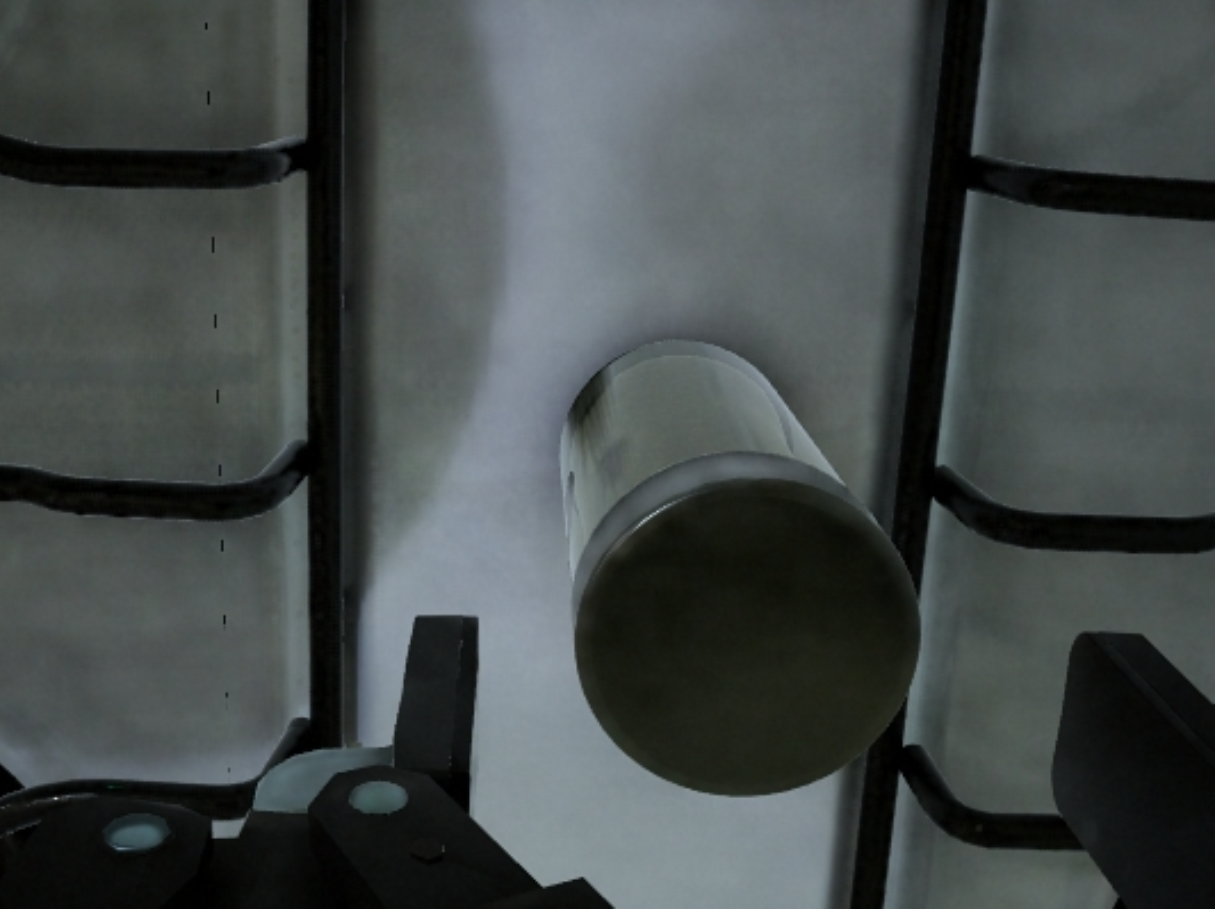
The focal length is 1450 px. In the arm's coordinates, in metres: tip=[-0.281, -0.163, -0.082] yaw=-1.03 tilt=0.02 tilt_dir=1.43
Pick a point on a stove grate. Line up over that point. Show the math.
Stove grate: pixel (1038, 527)
Where the gripper would land: (739, 633)
Error right in the picture ≈ 0.061 m
Error up in the picture ≈ -0.006 m (measured in the arm's xy plane; from this camera angle, the point appears above the landing spot)
Picture right, in the arm's axes = (cos(yaw), sin(yaw)) = (cos(-1.03), sin(-1.03)) = (0.515, -0.857)
Picture up, in the arm's axes = (-sin(yaw), cos(yaw)) = (0.857, 0.515)
Move = error right × picture right + error up × picture up = 0.061 × (0.515, -0.857) + (-0.006) × (0.857, 0.515) = (0.026, -0.055) m
Goal = tip + move = (-0.281, -0.163) + (0.026, -0.055) = (-0.255, -0.218) m
Distance to move = √(0.026² + (-0.055)²) = 0.061 m
Already lined up (within 0.02 m)? 0.061 ≥ 0.02, so no
